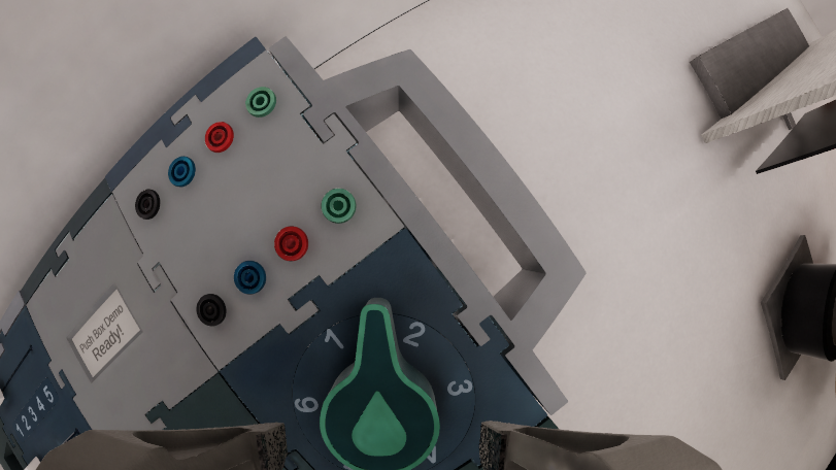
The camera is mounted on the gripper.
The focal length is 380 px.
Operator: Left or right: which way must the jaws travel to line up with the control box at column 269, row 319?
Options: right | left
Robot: left
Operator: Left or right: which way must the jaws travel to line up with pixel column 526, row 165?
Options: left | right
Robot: right
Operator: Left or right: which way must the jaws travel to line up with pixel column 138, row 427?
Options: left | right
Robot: left
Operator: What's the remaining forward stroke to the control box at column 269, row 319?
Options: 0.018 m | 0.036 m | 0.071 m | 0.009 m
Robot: 0.036 m
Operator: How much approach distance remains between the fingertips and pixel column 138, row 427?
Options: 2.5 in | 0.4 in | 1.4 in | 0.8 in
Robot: 1.4 in
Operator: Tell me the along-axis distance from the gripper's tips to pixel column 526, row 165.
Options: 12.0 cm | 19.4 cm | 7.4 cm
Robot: 12.0 cm
